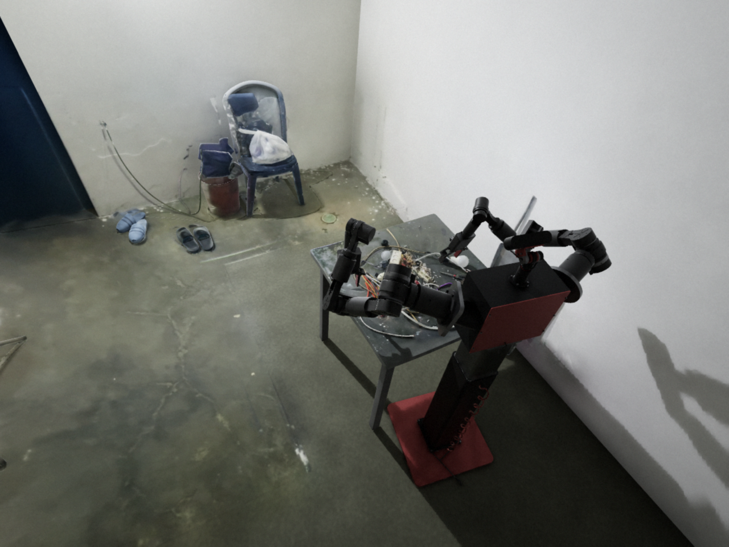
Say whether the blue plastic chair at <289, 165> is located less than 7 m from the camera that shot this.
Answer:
Yes
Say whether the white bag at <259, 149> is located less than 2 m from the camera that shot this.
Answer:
No
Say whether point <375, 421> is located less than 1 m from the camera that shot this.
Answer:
No
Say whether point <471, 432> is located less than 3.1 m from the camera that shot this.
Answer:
Yes
